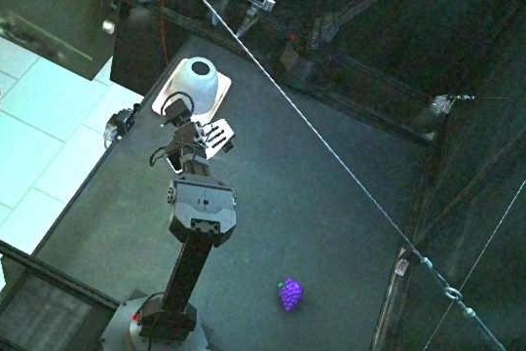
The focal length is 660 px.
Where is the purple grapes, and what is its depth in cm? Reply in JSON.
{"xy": [289, 299], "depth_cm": 141.8}
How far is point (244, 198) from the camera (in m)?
1.587
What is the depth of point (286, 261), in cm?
151.2
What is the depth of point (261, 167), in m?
1.654
